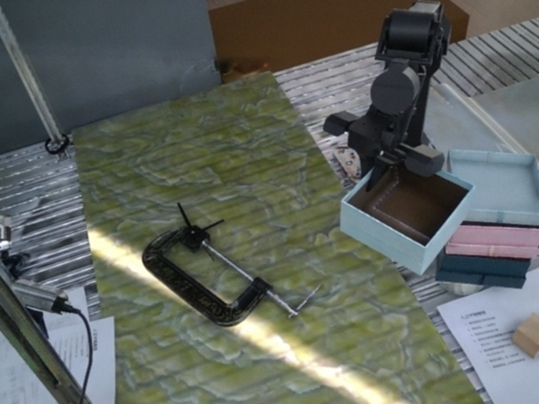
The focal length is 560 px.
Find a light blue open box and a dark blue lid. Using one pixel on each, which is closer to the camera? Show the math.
Light blue open box: pixel (418, 230), depth ≈ 88.0 cm
Dark blue lid: pixel (483, 281), depth ≈ 103.2 cm
Comparison: 88.0 < 103.2
Closer to the camera: light blue open box
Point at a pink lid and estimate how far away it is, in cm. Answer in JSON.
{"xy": [461, 249], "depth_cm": 98.9}
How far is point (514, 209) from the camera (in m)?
0.964
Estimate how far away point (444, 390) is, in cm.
98.1
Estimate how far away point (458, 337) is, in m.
1.036
